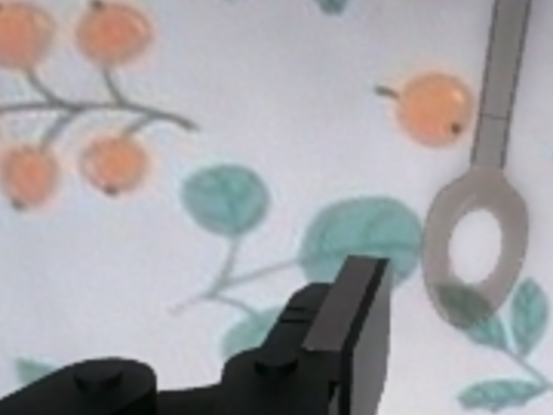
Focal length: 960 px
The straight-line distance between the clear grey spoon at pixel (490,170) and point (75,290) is 118 millimetres.
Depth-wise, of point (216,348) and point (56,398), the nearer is point (56,398).
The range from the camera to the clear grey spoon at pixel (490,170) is 252 millimetres.
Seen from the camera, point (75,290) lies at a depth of 281 millimetres.
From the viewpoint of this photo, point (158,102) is 265 millimetres away.
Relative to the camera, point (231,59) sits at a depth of 259 millimetres.
